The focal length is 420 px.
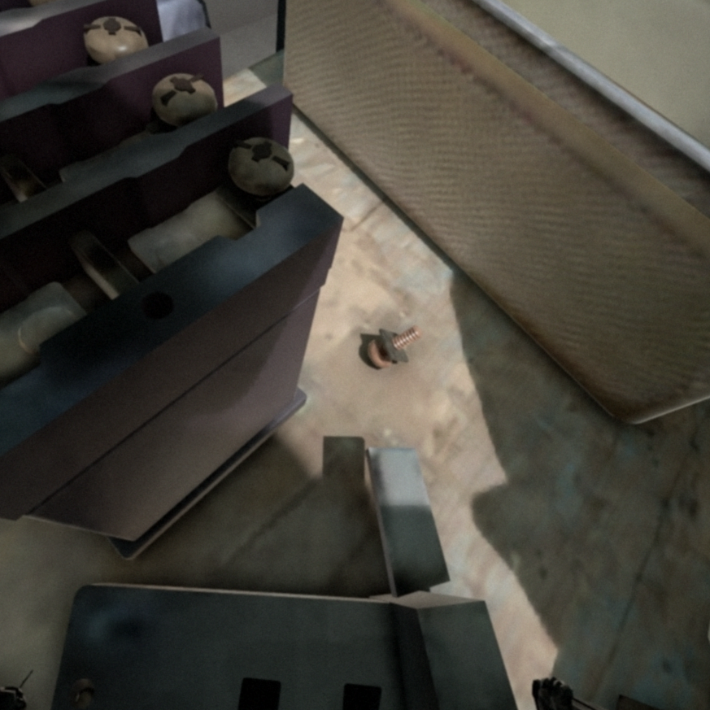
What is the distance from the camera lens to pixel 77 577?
86 mm

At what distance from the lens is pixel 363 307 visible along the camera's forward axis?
0.135 metres

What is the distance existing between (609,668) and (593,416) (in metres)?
0.065

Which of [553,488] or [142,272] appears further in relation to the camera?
[553,488]

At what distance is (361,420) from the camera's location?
0.118m

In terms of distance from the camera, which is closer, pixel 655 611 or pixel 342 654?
pixel 342 654

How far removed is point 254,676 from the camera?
70 mm

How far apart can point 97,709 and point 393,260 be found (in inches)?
5.28

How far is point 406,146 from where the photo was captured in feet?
0.456

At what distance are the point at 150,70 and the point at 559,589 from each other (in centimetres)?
13.7

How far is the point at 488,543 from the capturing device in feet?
0.362

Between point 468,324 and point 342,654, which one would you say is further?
point 468,324

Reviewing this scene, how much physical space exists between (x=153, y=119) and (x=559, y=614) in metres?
0.136

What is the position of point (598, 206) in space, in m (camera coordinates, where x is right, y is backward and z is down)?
(0.055, -0.106, -0.034)

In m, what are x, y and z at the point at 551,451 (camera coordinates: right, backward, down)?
(0.055, -0.127, 0.028)

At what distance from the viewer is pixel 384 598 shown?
89 millimetres

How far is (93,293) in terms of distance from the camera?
0.052 metres
